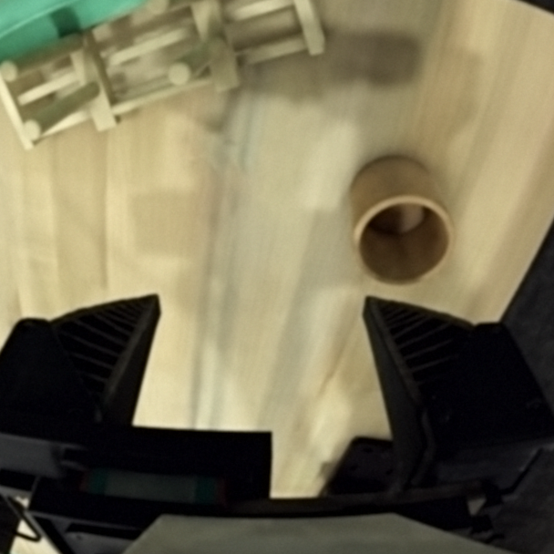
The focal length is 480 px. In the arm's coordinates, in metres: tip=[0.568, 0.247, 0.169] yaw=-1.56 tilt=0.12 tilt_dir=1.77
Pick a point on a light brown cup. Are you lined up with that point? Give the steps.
Light brown cup: at (392, 225)
Spot straight below the gripper: (285, 174)
Gap right in the picture ≈ 0.072 m
Gap up in the picture ≈ -0.028 m
Picture right, in the arm's axes = (cos(yaw), sin(yaw)) = (cos(-1.56), sin(-1.56)) = (0.011, -1.000)
Picture up, in the arm's axes = (-sin(yaw), cos(yaw)) = (1.000, 0.011)
Move = gap right * picture right + gap up * picture up = 0.072 * (0.011, -1.000) + (-0.028) * (1.000, 0.011) = (-0.027, -0.072) m
Target = tip + move = (0.568, 0.247) + (-0.027, -0.072) = (0.541, 0.175) m
Distance to move = sqrt((-0.027)^2 + (-0.072)^2) = 0.077 m
Lined up (within 0.02 m)? 0.077 >= 0.02, so no
